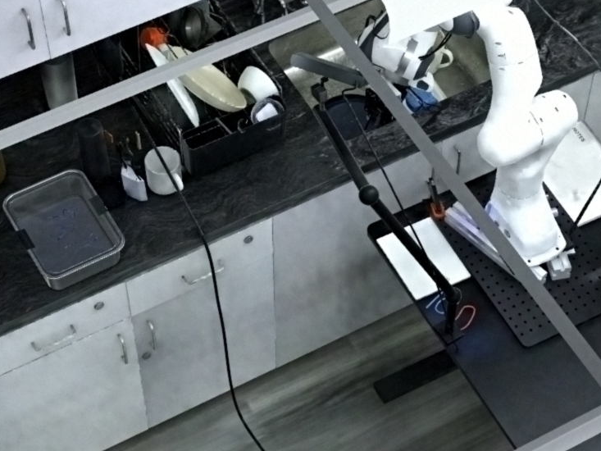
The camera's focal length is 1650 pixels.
If you measured straight from the utensil holder at pixel x=208, y=153 to the base cabinet door at pixel x=27, y=416 with a ruler, what would you get? Reply in plain English.

Roughly 0.82 meters in a straight line.

Please compute the straight-line distance between the clear rectangular container at pixel x=41, y=211 and the large cream plate at pixel x=216, y=89. Reply in plain English.

Best guess: 0.52 meters.

how wide is the clear rectangular container, more than 0.1 meters? Yes or no?

yes

Please report the distance between the lens and the base cabinet door at pixel x=27, y=416. Reply in plain English.

The camera is 4.11 meters from the base cabinet door at pixel x=27, y=416.

